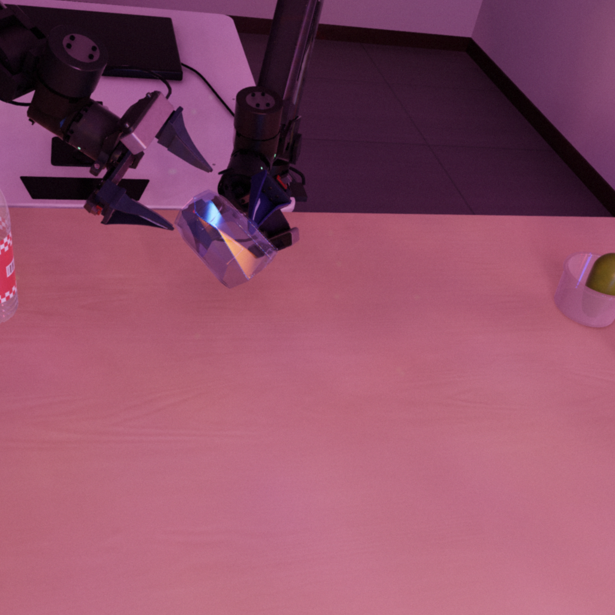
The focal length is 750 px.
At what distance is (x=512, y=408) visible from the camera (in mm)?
988

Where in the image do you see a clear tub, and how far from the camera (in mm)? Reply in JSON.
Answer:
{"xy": [571, 299], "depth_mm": 1144}

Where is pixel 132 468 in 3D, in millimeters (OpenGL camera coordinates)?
(-189, -174, -816)

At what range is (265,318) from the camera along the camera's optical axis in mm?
1040

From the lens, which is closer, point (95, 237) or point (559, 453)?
point (559, 453)

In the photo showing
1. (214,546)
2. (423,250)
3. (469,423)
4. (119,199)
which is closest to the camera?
(214,546)

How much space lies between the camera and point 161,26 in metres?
1.635

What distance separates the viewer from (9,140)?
1261mm

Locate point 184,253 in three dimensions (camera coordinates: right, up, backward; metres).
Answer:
(-0.183, 0.081, -1.121)

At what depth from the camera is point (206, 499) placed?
802mm

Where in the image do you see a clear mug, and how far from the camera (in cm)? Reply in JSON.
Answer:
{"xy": [200, 229], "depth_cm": 88.3}

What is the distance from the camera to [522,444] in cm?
94.2

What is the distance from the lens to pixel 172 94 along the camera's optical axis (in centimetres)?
147.2

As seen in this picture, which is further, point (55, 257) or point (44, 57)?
point (55, 257)

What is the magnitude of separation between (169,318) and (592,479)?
1.879 ft

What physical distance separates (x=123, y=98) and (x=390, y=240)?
594 millimetres

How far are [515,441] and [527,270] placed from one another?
0.389 metres

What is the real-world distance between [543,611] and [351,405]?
1.037ft

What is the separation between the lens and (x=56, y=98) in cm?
79.8
